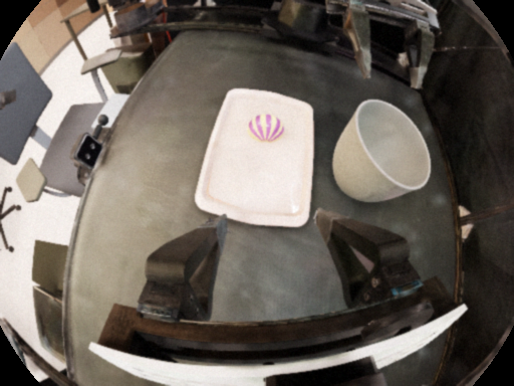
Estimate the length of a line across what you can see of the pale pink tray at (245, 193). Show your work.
Physical size ≈ 15.1 cm
Edges: (207, 144), (312, 170)
Size in the image = √((312 - 207)² + (170 - 144)²) = 108 px
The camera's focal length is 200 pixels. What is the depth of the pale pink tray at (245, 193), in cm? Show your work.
Distance from the camera = focal length · physical size / size in the image = 200 · 15.1 / 108 = 28.0 cm
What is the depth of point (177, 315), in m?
0.06
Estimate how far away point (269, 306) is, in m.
0.22
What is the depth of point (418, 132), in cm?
20.0
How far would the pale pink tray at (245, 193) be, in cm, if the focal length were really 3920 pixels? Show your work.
Distance from the camera = focal length · physical size / size in the image = 3920 · 15.1 / 108 = 548.1 cm
